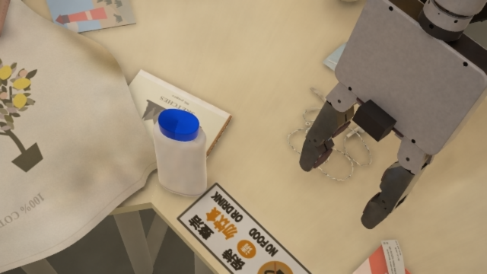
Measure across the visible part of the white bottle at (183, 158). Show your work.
Actual span ≈ 7.0 cm
Opposite edges: (156, 158), (206, 158)
Span in pixels = 206 - 156 = 50 px
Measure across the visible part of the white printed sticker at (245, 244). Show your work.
Actual span ≈ 8.4 cm
Opposite edges: (223, 267), (263, 226)
Span in pixels = √((263 - 223)² + (267 - 226)²) = 57 px
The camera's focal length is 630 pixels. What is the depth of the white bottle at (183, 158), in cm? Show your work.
Distance = focal length · actual span / span in pixels = 630 · 7.0 / 50 = 88.2 cm
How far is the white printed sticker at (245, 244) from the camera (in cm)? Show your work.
Distance = focal length · actual span / span in pixels = 630 · 8.4 / 57 = 92.8 cm
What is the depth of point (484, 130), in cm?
102.2
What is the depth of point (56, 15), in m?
1.067
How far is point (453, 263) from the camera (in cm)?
91.9
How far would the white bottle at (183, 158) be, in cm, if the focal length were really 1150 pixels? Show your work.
Distance = focal length · actual span / span in pixels = 1150 · 7.0 / 50 = 161.0 cm
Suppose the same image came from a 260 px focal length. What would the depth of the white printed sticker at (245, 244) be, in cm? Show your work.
Distance = focal length · actual span / span in pixels = 260 · 8.4 / 57 = 38.3 cm
